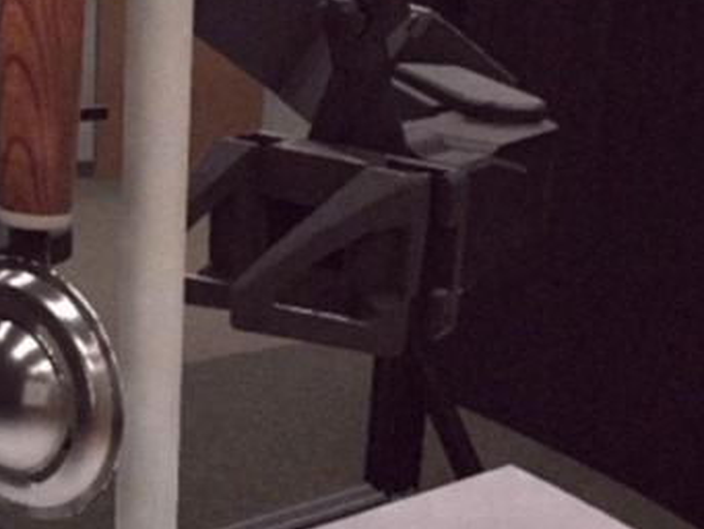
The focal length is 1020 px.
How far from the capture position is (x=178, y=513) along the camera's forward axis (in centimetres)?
190.4

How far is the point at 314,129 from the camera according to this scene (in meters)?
0.408

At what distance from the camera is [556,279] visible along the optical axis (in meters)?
2.217

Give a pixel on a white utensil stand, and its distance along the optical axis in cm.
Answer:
(166, 114), 29.1 cm

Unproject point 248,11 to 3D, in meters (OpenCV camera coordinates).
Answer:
(-0.078, -0.192, 0.768)

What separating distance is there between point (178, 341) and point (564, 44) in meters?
1.924

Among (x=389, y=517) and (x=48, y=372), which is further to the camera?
(x=389, y=517)

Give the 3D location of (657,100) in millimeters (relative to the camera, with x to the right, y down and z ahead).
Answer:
(599, -322, 1976)

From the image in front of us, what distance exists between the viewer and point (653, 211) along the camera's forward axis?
2004mm

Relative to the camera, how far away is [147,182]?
0.295 m

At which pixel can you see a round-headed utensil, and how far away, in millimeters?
[13,389], 266 millimeters

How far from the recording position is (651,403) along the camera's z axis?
80.29 inches

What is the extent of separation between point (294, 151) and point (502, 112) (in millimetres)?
147

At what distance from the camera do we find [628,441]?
2.106 m

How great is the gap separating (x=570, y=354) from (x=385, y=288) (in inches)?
74.75

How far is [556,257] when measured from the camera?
2208 millimetres
